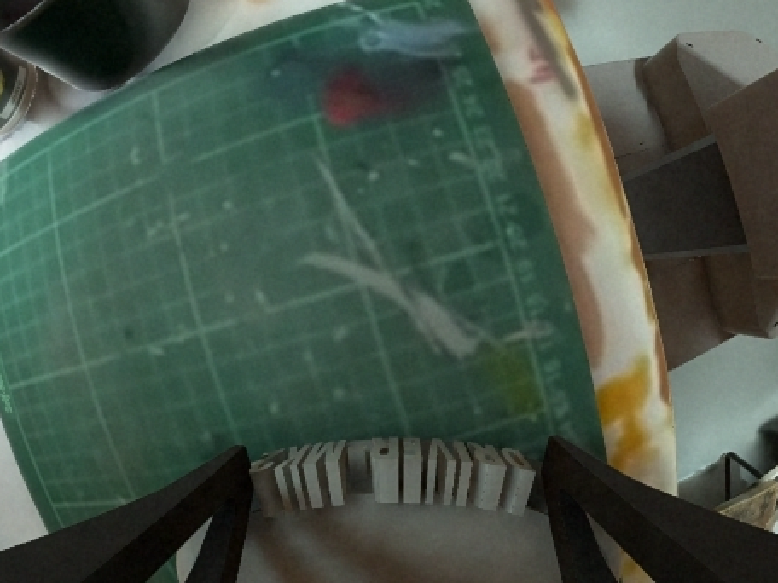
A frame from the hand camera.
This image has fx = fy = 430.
Q: Say whether I should move up or down, in my camera's view, to point at the black cup located at 115,0.
A: up
Q: Say whether I should move up or down, in my camera's view, to point at the green cutting mat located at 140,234.
A: up
Q: Say whether I should move up or down, in my camera's view, to point at the point at 98,150.
A: up
Q: Say whether I should move up or down, in my camera's view, to point at the point at 396,84.
A: up
Q: Given the gripper's current pointing direction, how far ahead of the fingertips is the black cup located at 115,0? Use cm. Number only.
A: 2.1
